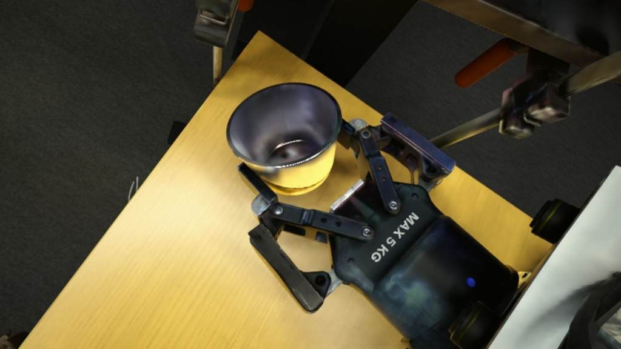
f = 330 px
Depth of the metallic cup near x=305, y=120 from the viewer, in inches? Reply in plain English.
As far as I can tell, the metallic cup near x=305, y=120 is 10.4 in from the camera.
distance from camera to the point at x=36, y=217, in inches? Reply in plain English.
The camera sees the point at x=36, y=217 at a depth of 34.5 in.
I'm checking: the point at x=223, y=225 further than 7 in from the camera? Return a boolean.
true
